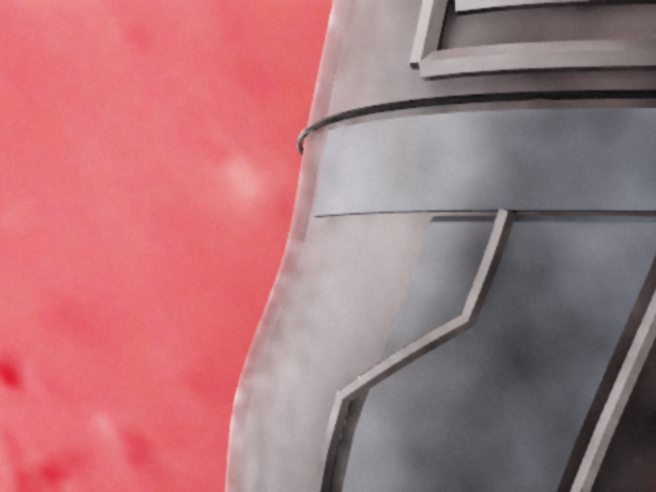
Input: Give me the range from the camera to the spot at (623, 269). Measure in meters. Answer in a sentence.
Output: The range from the camera to the spot at (623, 269) is 0.047 meters.
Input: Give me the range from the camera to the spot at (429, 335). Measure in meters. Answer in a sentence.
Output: The range from the camera to the spot at (429, 335) is 0.049 meters.
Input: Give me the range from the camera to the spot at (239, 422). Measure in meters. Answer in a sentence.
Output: The range from the camera to the spot at (239, 422) is 0.061 meters.
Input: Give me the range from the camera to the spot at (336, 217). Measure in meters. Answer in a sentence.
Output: The range from the camera to the spot at (336, 217) is 0.054 meters.
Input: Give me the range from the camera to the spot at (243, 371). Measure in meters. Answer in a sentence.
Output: The range from the camera to the spot at (243, 371) is 0.063 meters.
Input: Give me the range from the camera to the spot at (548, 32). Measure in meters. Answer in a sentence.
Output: The range from the camera to the spot at (548, 32) is 0.047 meters.
